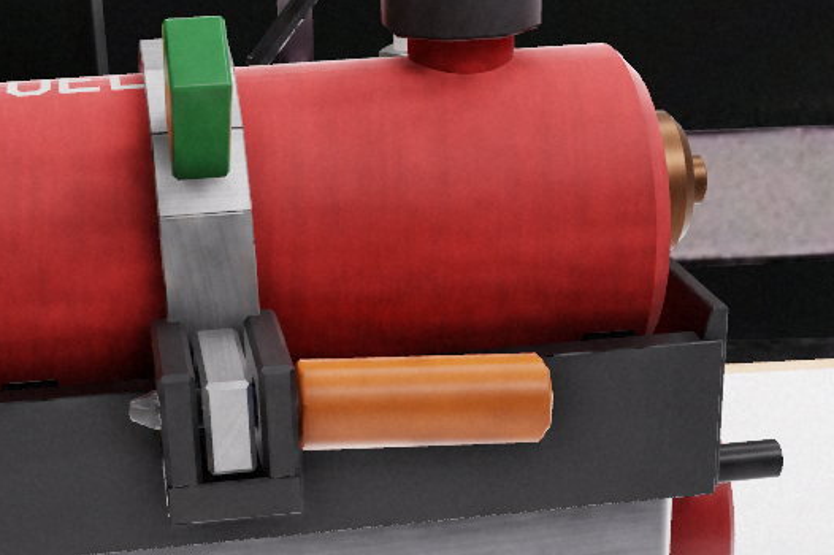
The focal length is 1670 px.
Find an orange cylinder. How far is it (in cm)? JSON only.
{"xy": [352, 414], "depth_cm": 27.3}
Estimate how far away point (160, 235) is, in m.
0.284
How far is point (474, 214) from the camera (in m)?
0.296
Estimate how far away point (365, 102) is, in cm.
30.0
